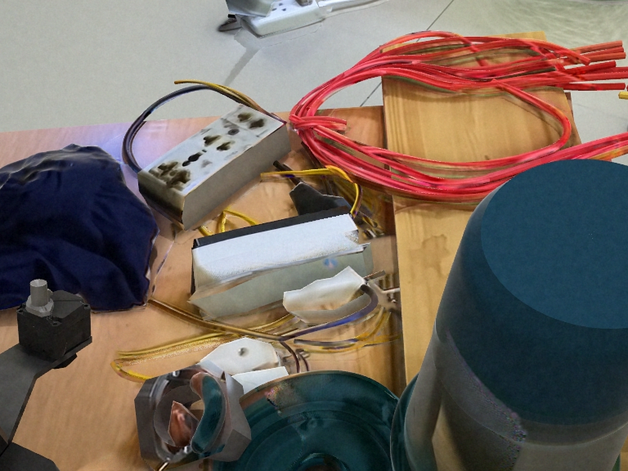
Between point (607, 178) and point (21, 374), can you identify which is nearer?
point (607, 178)

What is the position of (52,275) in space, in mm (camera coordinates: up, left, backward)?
(-28, 178, -515)

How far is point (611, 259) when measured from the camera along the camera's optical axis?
25.7 cm

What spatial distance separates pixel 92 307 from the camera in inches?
20.28

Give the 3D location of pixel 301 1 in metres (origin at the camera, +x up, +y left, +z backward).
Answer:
(0.393, 0.021, -1.271)

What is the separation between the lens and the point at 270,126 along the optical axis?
1.923 feet

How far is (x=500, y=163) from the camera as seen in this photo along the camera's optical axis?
527mm

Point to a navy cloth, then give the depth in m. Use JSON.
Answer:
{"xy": [14, 222], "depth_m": 0.514}

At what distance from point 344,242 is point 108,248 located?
0.166 meters

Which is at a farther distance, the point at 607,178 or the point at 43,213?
the point at 43,213

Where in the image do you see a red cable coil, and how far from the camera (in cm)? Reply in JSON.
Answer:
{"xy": [322, 131], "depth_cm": 59.1}

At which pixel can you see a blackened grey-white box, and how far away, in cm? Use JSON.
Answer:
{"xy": [169, 186], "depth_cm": 54.8}

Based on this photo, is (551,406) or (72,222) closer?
(551,406)

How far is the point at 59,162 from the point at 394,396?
0.289 m

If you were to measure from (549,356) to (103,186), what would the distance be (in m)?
0.375

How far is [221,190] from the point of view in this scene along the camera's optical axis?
56.7cm

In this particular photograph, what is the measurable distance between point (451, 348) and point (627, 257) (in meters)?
0.073

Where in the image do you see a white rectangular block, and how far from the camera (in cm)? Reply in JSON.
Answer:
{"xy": [324, 235], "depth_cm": 48.7}

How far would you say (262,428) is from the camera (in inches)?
17.00

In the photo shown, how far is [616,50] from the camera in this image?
603 mm

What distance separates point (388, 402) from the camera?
419mm
